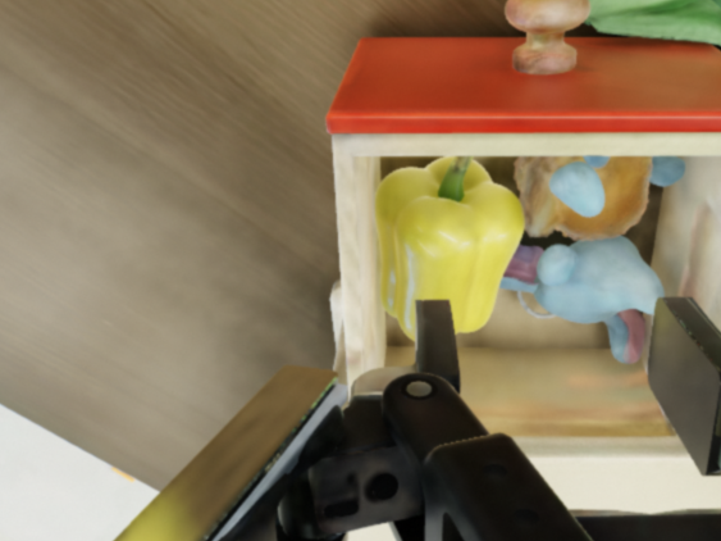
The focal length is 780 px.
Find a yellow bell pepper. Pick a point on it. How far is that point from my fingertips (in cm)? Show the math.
Where the fingertips would meet: at (547, 333), depth ≈ 17.5 cm
Yellow bell pepper: at (445, 244), depth ≈ 24.4 cm
Forward = object depth - fingertip depth = 24.4 - 17.5 = 6.9 cm
Right of the fingertips ≈ -1.9 cm
Down from the fingertips ≈ -2.5 cm
Straight-line distance = √(forward² + right² + down²) = √(6.9² + (-1.9)² + (-2.5)²) = 7.6 cm
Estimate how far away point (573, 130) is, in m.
0.19
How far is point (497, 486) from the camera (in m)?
0.10
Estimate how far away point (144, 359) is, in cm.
35.8
